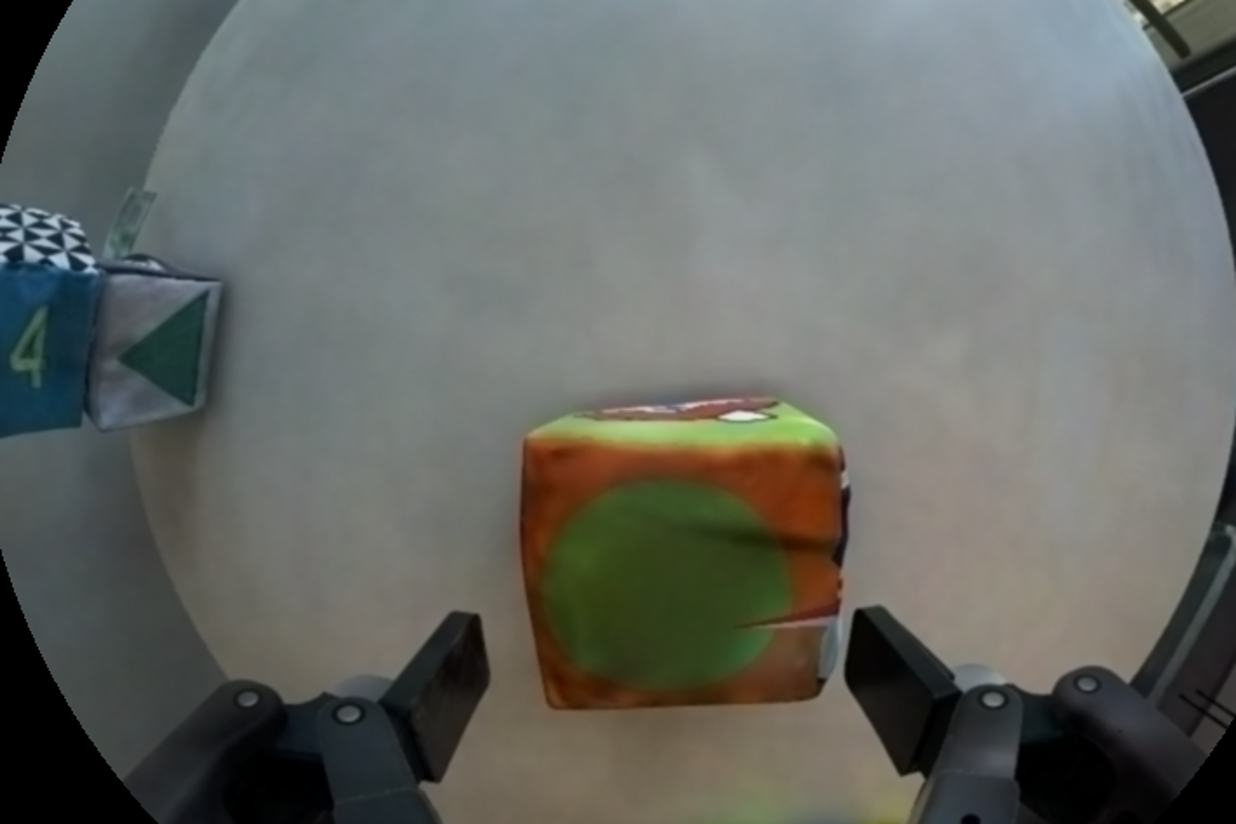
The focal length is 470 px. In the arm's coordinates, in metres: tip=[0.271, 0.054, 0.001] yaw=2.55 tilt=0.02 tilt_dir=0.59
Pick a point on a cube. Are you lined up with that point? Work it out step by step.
Cube: at (146, 381)
Where the gripper would land: (665, 521)
Error right in the picture: about -0.254 m
Error up in the picture: about 0.056 m
Picture right, in the arm's axes = (cos(yaw), sin(yaw)) = (cos(2.55), sin(2.55)) = (-0.830, 0.558)
Picture up, in the arm's axes = (-sin(yaw), cos(yaw)) = (-0.558, -0.830)
Move = error right * picture right + error up * picture up = -0.254 * (-0.830, 0.558) + 0.056 * (-0.558, -0.830) = (0.180, -0.188) m
New position = tip + move = (0.271, 0.054) + (0.180, -0.188) = (0.451, -0.134) m
Length of the move = sqrt(0.180^2 + (-0.188)^2) = 0.260 m
Lined up (within 0.02 m)? 0.260 >= 0.02, so no
